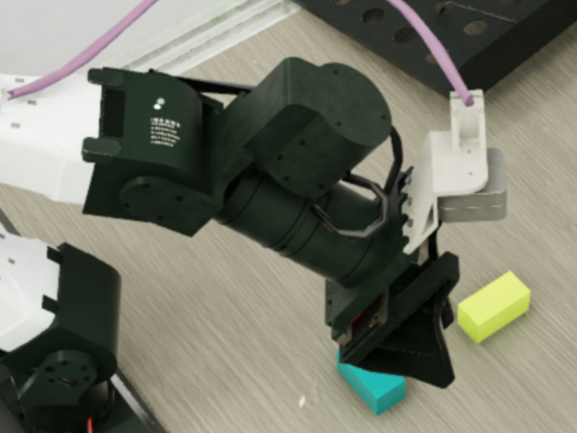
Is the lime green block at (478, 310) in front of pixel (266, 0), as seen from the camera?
Yes
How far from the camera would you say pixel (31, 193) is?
4.6ft
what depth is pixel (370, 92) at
3.3ft
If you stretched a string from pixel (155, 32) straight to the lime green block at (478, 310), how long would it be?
1.5ft
